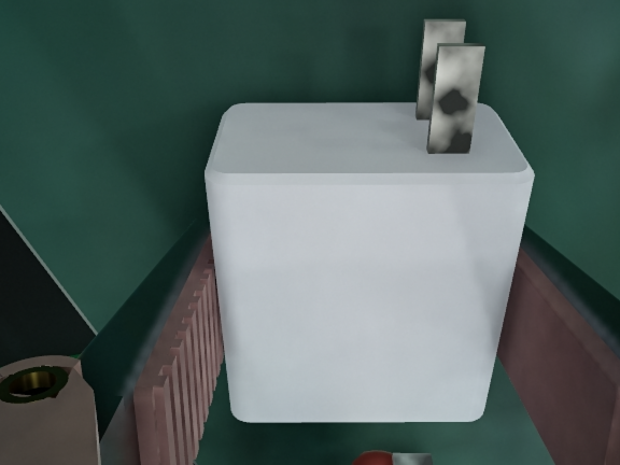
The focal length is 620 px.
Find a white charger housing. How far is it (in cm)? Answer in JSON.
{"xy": [403, 194], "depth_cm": 8.8}
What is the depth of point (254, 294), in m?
0.098
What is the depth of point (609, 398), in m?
0.067
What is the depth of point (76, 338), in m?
0.756
